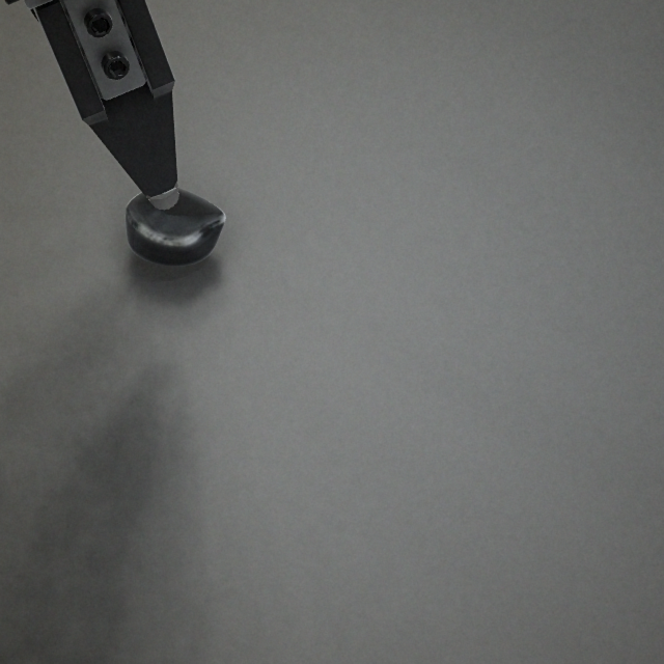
The actual distance between the point at (66, 32) and the point at (113, 63) is close to 1 cm.
The actual distance between the point at (129, 104) and the point at (84, 119) is close to 1 cm.
The actual distance between the point at (72, 91) and the point at (176, 243) is close to 6 cm.
The depth of the point at (176, 243) is 43 cm.
From where the picture was taken, the point at (66, 32) is about 37 cm away.
The range from the camera to the point at (129, 104) is 39 cm.
Relative to the camera, the point at (72, 91) sits at a depth of 38 cm.
In this image, the depth of the point at (84, 119) is roughly 39 cm.
